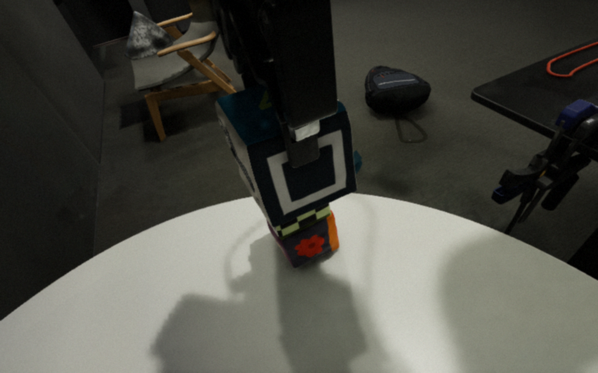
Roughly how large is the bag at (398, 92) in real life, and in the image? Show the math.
Physical size ≈ 39.4 cm
Edges: (364, 85), (427, 99)
Size in the image = sqrt((427 - 364)^2 + (99 - 85)^2) = 65 px
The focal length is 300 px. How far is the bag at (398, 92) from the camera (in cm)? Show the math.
Distance from the camera = focal length * physical size / size in the image = 300 * 39.4 / 65 = 181.8 cm
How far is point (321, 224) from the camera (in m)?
0.390
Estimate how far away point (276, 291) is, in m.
0.411
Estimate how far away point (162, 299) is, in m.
0.430
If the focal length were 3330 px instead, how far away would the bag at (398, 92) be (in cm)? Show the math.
Distance from the camera = focal length * physical size / size in the image = 3330 * 39.4 / 65 = 2018.5 cm
